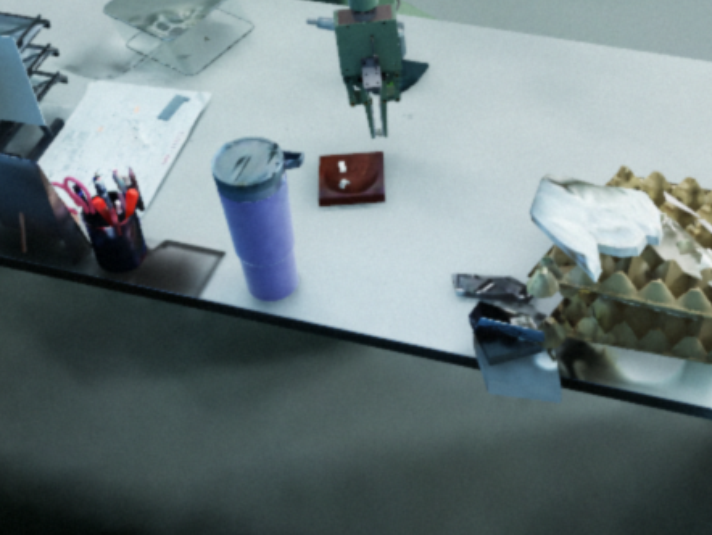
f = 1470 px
Q1. Is the crumpled white sheet near (577, 229) further away from the camera than the brown wooden block near (361, 170)? Return JSON.
A1. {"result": false}

Q2. depth from camera for the purple tumbler near (269, 213)
(in feet) Round it. Return JSON.
A2. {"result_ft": 7}

Q3. Estimate how far from the lens the spot at (52, 165) is. (in feet) Round it. Return JSON.
A3. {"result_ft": 8}

Q4. What depth does the camera see the spot at (208, 13) at? (in feet) Round it. Return JSON.
A4. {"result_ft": 8}

Q5. Say whether the spot at (704, 248) sits closer to the lens than the spot at (91, 163) does. Return JSON.
A5. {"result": true}

Q6. Tell me the distance from the viewpoint to the spot at (68, 224). (in feet) Round it. Return JSON.
A6. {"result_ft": 7}

Q7. How far is the brown wooden block near (361, 170) to the purple tumbler near (269, 213)? (in feet) Round it. Return JSON.
A7. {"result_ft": 1}

Q8. Distance, the spot at (477, 287) to the spot at (68, 224)? (in feet) Round it. Return JSON.
A8. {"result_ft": 2}

